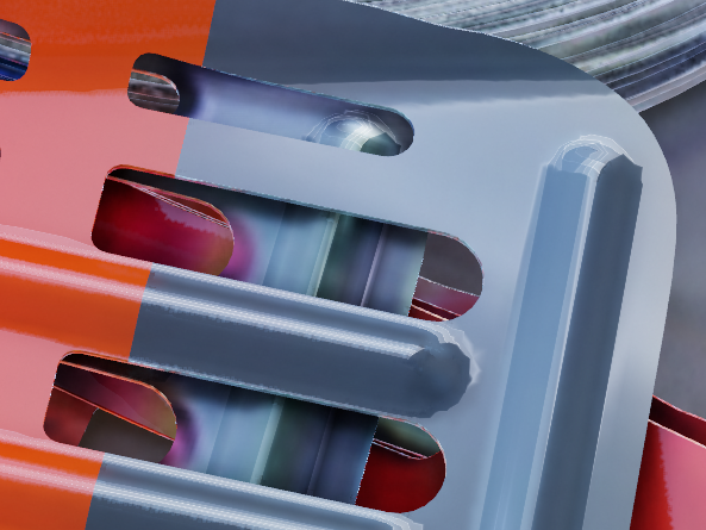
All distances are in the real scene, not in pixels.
**Question:** What is the distance between the spot at pixel (487, 312) and the spot at pixel (161, 22), measured point to point? Tell me briefly.
**Answer:** approx 105 millimeters

**Question:** Compute the depth of the spot at pixel (281, 130) in camera coordinates. Tell me briefly.
**Answer:** Approximately 920 millimeters.

**Question:** The spot at pixel (526, 228) closer than 600 millimeters to the lens? Write 1 for yes and 0 for no.
**Answer:** 0

**Question:** Can you tell how far the spot at pixel (262, 64) is from the camera? Answer in a sentence.
**Answer:** That's 919 millimeters.

